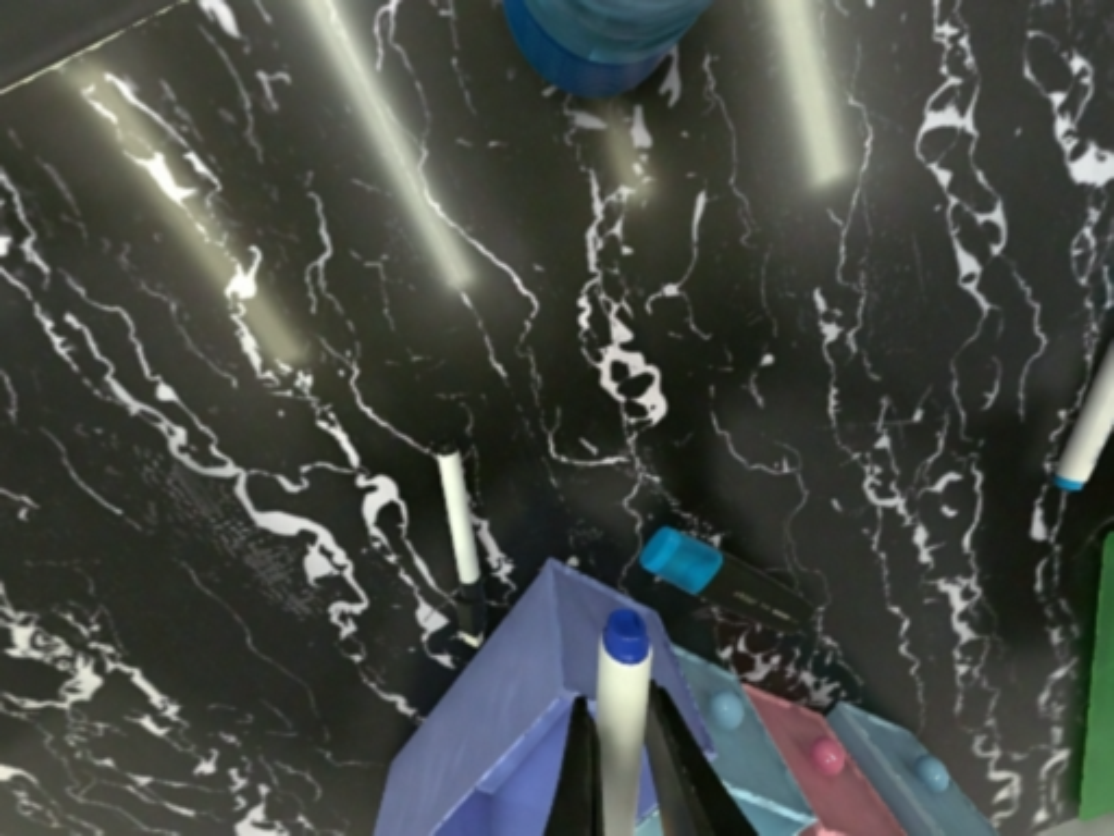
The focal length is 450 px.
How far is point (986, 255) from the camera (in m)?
0.20
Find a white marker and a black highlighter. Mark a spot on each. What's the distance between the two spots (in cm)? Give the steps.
White marker: at (1067, 477), depth: about 24.1 cm
Black highlighter: at (740, 593), depth: about 23.5 cm
Difference across the image: about 18.8 cm
Depth difference = 24.1 - 23.5 = 0.6 cm
Total distance = sqrt(difference across the image^2 + depth difference^2) = sqrt(18.8^2 + 0.6^2) = 18.8 cm
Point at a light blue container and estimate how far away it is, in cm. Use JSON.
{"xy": [930, 797], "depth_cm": 25.6}
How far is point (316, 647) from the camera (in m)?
0.23
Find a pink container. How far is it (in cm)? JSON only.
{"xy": [817, 780], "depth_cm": 23.8}
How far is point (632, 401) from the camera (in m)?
0.21
